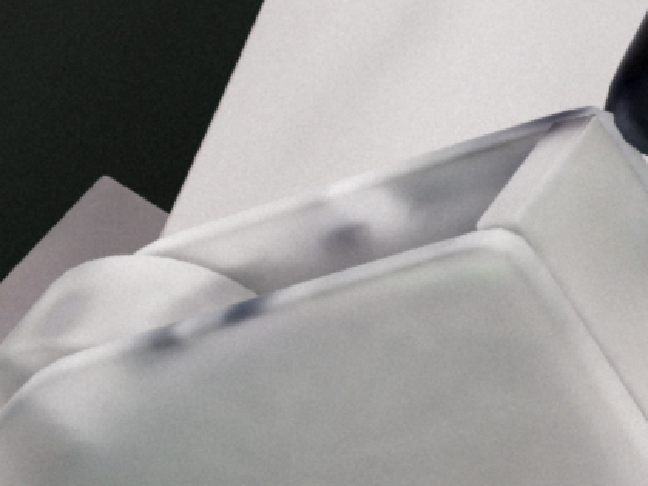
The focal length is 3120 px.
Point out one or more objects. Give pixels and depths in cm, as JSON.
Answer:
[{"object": "grey tape dispenser", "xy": [323, 434], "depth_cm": 89.1}]

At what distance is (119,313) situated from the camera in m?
0.927

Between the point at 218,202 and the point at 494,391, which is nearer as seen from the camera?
the point at 494,391

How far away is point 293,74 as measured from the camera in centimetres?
119.4

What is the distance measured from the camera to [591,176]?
859 millimetres

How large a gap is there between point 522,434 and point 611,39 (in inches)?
10.04

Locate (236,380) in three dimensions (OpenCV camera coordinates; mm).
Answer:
(-25, 39, 891)

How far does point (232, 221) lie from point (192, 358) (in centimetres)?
5.9

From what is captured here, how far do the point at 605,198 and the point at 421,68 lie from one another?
28.8 centimetres

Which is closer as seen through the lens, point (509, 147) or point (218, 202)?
point (509, 147)

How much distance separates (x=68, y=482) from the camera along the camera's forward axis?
938mm

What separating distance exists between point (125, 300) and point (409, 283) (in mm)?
116

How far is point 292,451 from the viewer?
898 millimetres

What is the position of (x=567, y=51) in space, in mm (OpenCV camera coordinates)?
(85, -67, 1094)

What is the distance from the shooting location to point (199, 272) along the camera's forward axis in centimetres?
93.9

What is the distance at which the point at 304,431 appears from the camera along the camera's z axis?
0.892 m

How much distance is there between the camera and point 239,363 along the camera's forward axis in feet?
2.910
